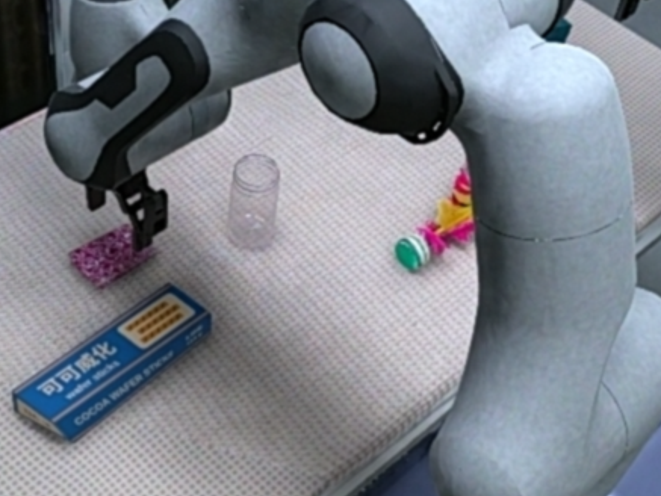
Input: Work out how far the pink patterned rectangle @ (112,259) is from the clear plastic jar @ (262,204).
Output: about 19cm
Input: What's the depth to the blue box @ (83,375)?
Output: about 130cm
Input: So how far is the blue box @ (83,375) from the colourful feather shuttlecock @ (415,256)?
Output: about 41cm
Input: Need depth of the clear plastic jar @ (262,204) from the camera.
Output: about 143cm
